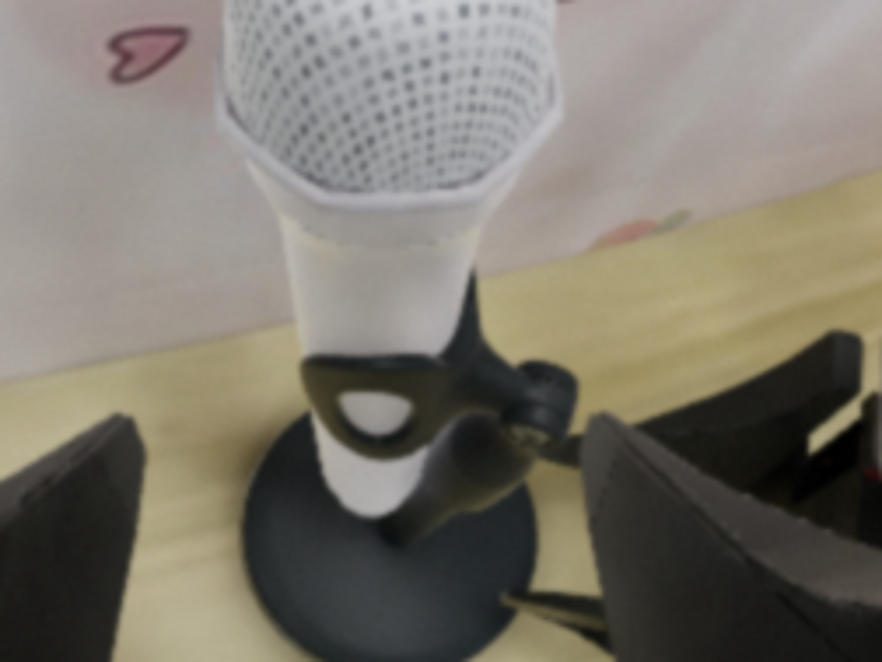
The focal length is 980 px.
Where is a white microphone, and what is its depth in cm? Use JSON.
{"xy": [432, 43], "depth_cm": 10.7}
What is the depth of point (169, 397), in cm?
36.9
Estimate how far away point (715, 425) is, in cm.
29.4
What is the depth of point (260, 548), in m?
0.332
